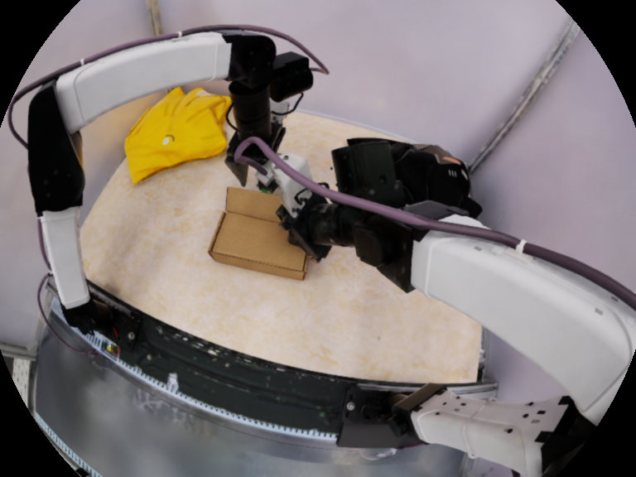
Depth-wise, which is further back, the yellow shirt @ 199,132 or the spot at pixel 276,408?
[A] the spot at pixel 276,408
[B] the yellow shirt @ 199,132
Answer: [B]
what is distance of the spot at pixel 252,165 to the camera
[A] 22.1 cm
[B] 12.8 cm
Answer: [A]
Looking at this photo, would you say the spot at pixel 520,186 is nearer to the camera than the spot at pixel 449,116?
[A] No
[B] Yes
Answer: [B]
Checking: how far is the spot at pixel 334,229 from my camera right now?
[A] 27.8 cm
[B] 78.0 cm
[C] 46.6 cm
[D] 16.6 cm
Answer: [A]
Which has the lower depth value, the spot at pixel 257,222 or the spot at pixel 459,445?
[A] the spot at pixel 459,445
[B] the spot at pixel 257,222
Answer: [A]
